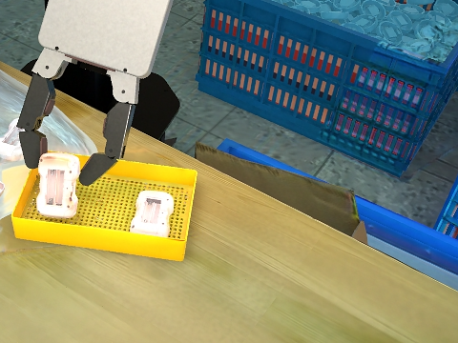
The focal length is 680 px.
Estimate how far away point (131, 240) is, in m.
0.93
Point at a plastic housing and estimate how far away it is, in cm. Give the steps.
Location: (50, 169)
Endpoints: (56, 217), (60, 152)
Size in the image = √((60 - 56)² + (217 - 152)²) = 65 px
Physical size ≈ 8.9 cm
Depth = focal length · physical size / size in the image = 680 · 8.9 / 65 = 93.1 cm
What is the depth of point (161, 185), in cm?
103.4
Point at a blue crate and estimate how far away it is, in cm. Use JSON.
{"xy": [352, 69], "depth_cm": 213.8}
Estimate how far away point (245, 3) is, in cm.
222.1
